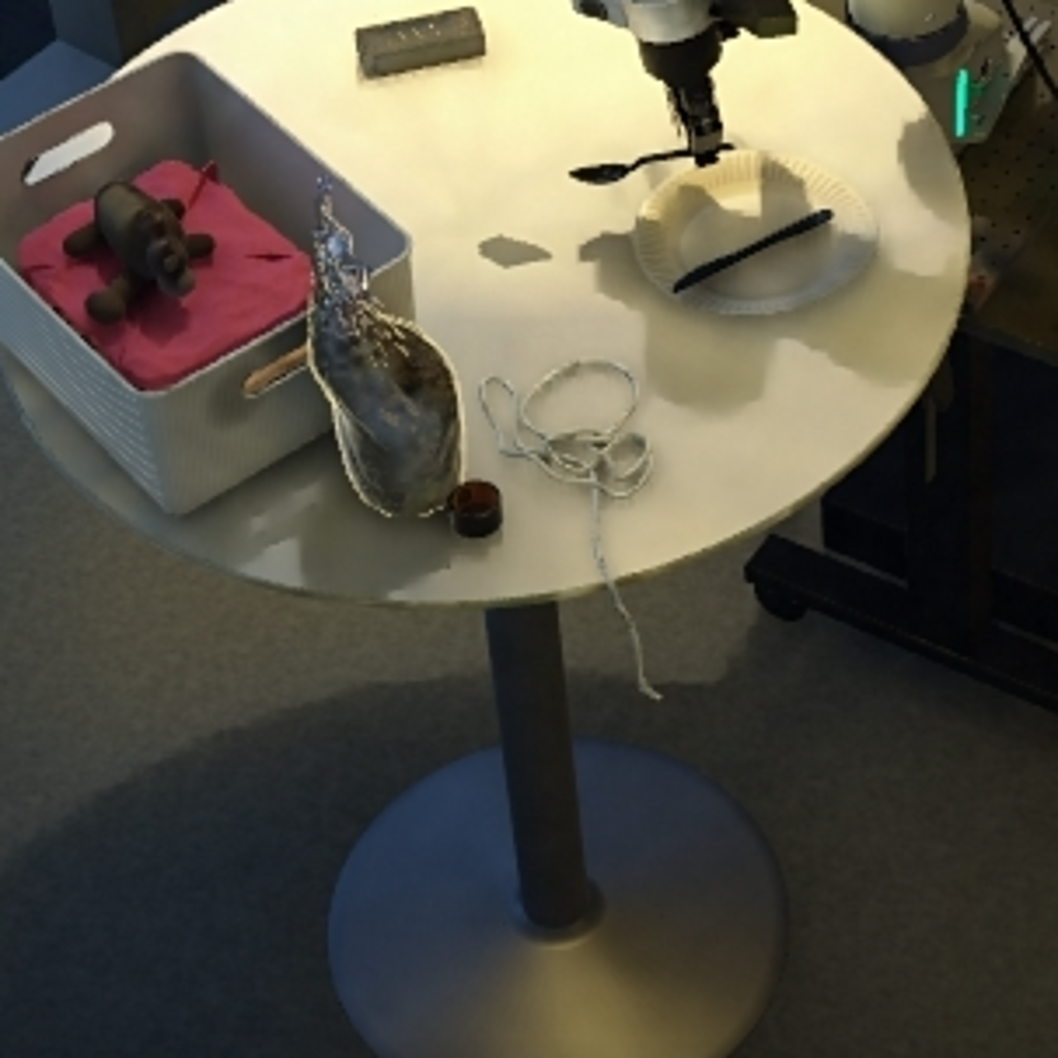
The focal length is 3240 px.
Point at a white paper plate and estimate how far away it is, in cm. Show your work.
Position in the image: (675, 235)
Edges: (632, 232), (879, 232)
Size in pixels = 879 - 632 = 247 px
Real size ~ 22.6 cm
Depth = focal length * real size / size in pixels = 3240 * 22.6 / 247 = 296.5 cm
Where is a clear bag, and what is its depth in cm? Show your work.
Position in the image: (399, 378)
Edges: (317, 179), (432, 512)
Size in pixels = sqrt((432 - 317)**2 + (512 - 179)**2) = 352 px
Real size ~ 30.2 cm
Depth = focal length * real size / size in pixels = 3240 * 30.2 / 352 = 278.0 cm
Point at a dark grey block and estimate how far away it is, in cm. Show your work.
Position in the image: (410, 50)
Edges: (356, 55), (484, 29)
Size in pixels = sqrt((484 - 356)**2 + (55 - 29)**2) = 131 px
Real size ~ 13.1 cm
Depth = focal length * real size / size in pixels = 3240 * 13.1 / 131 = 324.0 cm
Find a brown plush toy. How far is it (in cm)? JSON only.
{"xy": [155, 221], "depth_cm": 285.7}
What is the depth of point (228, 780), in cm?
397.6
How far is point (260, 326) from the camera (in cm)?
286.3
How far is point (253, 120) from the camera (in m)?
2.979
